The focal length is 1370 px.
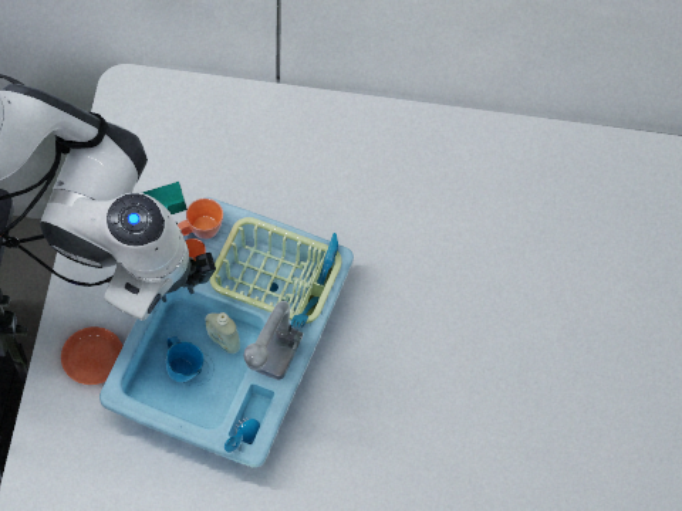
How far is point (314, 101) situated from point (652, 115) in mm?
590

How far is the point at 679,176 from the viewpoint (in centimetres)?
239.1

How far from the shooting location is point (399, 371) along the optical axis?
2192 mm

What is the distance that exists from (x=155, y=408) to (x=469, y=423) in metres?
0.494

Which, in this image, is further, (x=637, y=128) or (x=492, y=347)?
(x=637, y=128)

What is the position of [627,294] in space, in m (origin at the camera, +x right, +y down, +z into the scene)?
(0.474, 0.065, 2.278)

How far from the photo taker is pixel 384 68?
236.4 cm

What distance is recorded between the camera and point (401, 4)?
2203mm

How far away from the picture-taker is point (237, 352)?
214.8 centimetres

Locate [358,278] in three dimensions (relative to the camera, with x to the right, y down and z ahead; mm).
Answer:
(29, 39, 2264)

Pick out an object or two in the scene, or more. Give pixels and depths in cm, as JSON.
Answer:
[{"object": "blue utensil", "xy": [249, 435], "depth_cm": 202.7}, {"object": "orange cup", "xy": [205, 224], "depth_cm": 217.6}, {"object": "grey toy faucet", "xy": [282, 337], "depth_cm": 204.6}, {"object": "blue cup", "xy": [181, 368], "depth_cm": 213.0}, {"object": "yellow-green dish rack", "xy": [316, 290], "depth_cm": 215.8}]

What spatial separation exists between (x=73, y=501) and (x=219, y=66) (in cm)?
81.2

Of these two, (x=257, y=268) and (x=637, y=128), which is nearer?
(x=257, y=268)

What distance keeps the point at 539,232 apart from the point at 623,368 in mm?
274

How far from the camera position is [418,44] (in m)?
2.291

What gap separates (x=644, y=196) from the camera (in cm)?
236.8

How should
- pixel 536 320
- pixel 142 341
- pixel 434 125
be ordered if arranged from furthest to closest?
pixel 434 125
pixel 536 320
pixel 142 341

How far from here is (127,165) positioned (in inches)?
69.28
